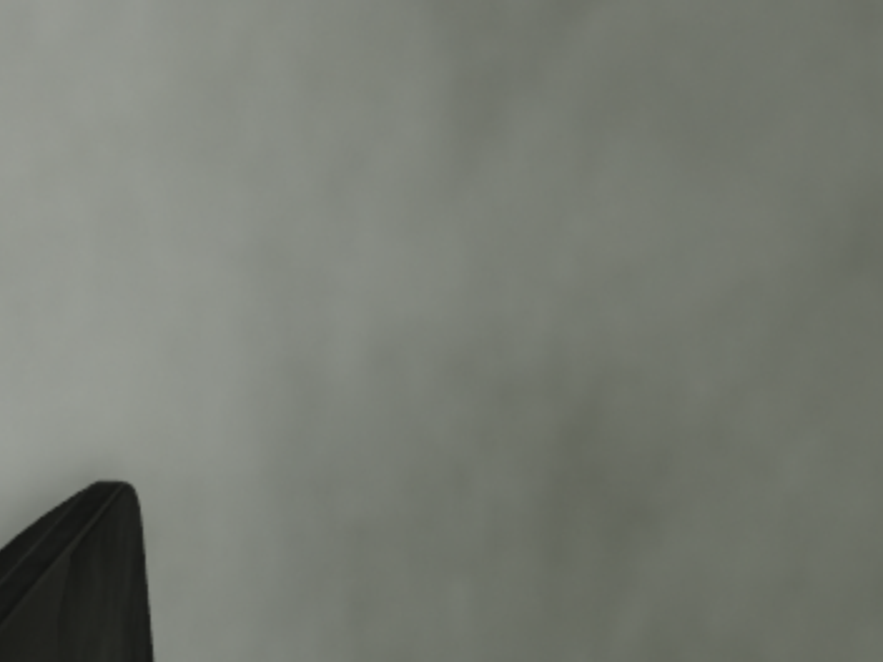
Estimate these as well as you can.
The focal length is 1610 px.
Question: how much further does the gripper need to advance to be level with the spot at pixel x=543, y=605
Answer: 3 cm

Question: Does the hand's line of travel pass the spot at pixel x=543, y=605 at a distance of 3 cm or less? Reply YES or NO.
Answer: YES

